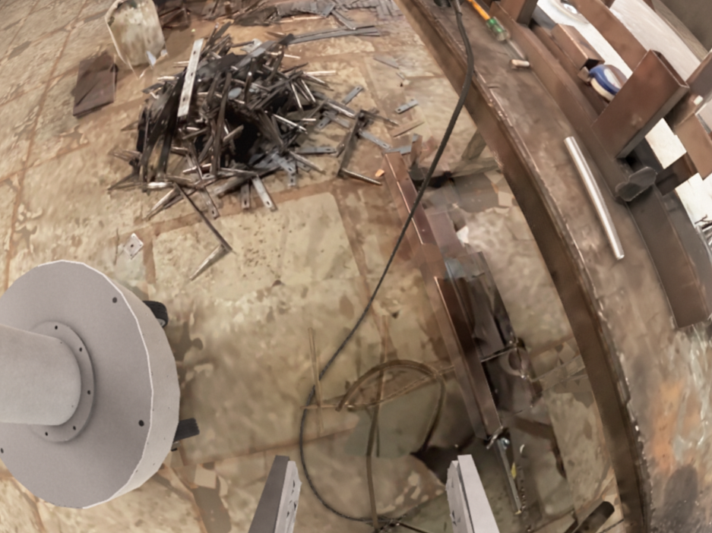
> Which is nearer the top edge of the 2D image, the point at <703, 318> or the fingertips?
the point at <703, 318>
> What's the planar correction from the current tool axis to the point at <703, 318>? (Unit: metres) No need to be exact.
0.36 metres right; 0.05 metres down
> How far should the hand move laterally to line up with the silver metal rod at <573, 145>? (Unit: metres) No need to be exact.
0.23 metres right
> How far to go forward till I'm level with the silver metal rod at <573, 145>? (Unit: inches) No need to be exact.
approximately 12 inches
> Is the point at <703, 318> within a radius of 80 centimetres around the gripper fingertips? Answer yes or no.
yes
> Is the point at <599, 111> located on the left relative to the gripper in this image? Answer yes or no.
no
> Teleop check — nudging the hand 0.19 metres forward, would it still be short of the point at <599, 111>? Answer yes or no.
yes
